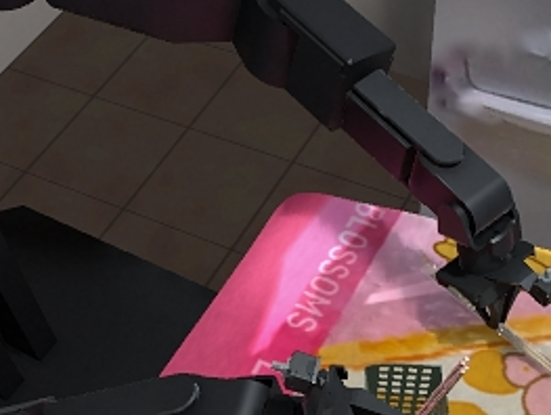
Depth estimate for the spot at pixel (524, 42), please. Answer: 5 ft
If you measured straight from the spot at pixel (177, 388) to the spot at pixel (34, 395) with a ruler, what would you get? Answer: 3 ft
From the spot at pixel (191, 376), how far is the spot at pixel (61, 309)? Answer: 3 ft
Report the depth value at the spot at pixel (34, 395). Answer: 5 ft
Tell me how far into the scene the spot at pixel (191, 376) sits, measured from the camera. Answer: 3 ft
